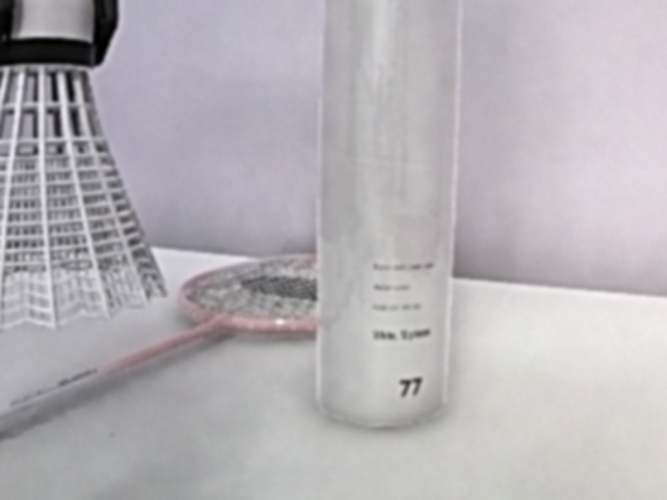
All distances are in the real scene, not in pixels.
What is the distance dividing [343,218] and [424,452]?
0.353 ft

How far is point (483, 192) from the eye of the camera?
607 mm

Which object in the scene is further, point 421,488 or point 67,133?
point 421,488

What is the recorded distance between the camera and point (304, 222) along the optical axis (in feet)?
2.240

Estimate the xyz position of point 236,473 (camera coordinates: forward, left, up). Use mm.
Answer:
(255, 40, -90)

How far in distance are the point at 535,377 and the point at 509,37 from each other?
349mm

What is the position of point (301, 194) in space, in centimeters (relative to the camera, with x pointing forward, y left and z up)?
(67.9, 3.3, 5.7)

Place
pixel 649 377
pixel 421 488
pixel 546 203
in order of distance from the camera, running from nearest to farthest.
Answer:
pixel 421 488, pixel 649 377, pixel 546 203

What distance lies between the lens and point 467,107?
60.0 centimetres

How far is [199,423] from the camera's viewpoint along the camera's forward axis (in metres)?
0.300

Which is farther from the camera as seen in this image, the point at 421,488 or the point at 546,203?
the point at 546,203

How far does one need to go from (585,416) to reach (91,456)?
233 millimetres

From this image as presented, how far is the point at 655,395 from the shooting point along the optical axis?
32.2 centimetres

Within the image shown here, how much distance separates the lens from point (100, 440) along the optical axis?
27.7 cm

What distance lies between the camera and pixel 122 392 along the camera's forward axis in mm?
332

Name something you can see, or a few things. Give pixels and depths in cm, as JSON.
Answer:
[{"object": "white shuttlecock tube", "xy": [408, 41], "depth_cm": 26.7}]

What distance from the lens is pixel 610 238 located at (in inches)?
22.38

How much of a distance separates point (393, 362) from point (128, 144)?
567 millimetres
